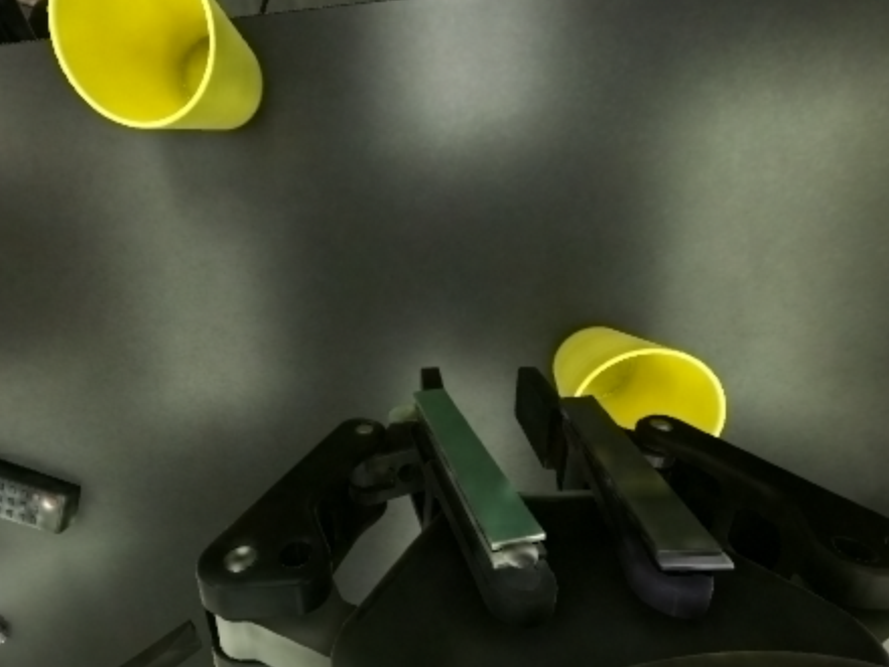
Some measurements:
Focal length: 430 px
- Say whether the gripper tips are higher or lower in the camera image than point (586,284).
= Lower.
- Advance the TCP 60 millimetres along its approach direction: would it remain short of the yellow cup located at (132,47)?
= Yes.
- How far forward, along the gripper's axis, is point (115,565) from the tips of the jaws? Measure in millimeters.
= 163
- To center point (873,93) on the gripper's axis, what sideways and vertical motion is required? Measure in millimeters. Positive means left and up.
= (-240, 129)
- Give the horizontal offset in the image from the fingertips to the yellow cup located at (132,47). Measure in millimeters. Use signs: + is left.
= 175
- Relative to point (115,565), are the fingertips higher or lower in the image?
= Higher.
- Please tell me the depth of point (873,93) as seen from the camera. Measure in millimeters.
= 245
